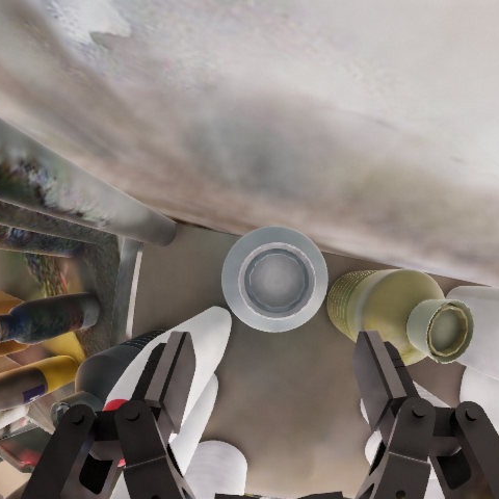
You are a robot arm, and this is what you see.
how far to strafe and how far to raise or lower to aim at pixel (208, 466) -> left: 79 millimetres and down: 279 millimetres
The gripper should point straight at pixel (80, 189). How far must it move in each in-plane direction? -> left: 130 millimetres and up: 56 millimetres
Where does the dark bottle located at (57, 313) sit, left or right, with respect to the gripper? -> left
How far must the end effector move forward until its tips are level with the dark bottle located at (57, 313)? -> about 123 millimetres
